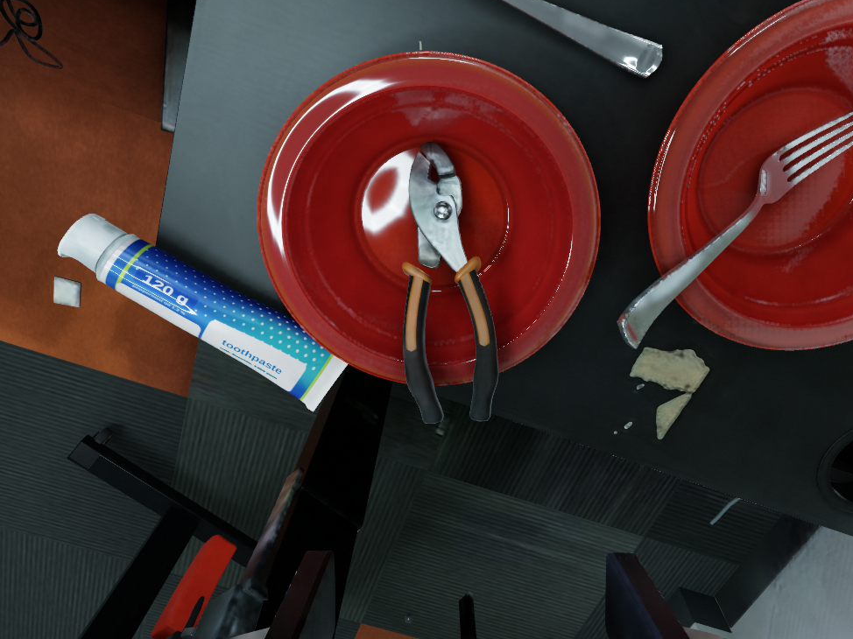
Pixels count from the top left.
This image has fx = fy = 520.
1. fingers to the silver fork located at column 627, row 323 how far
1: 58.9cm 2: 29.8cm 3: 15.1cm 4: 116.4cm
3: 15.1cm
2. How far off are the gripper fingertips from the silver utensil located at column 639, row 59?
1: 26.0cm 2: 16.8cm 3: 40.1cm
1: 26.0cm
3. What would it take, sideways and vertically, for the arm to point at the pliers located at column 446, row 196?
1: left by 0.7cm / down by 12.1cm 2: left by 0.7cm / up by 12.1cm
2: left by 0.7cm / up by 12.1cm
